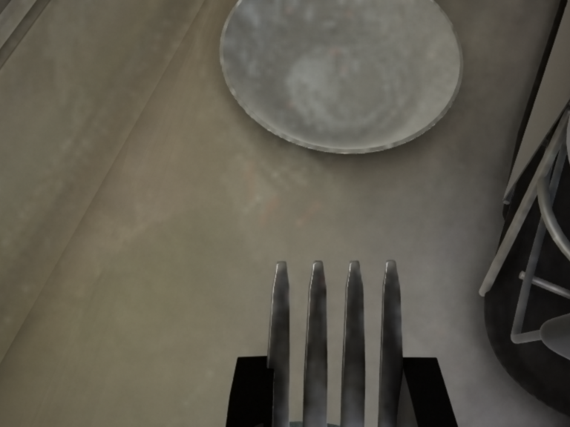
Judging from the image, how far is the surface at column 353, row 313 from the silver fork at column 352, row 341, in meters? Just the number.
0.005
Judging from the image, how far is the surface at column 247, row 267 from the surface at column 536, row 252, in meters? Just the number.
0.139
How far are the surface at column 355, row 94 and the surface at column 342, row 393 from each other, in meters? Just the number.
0.259
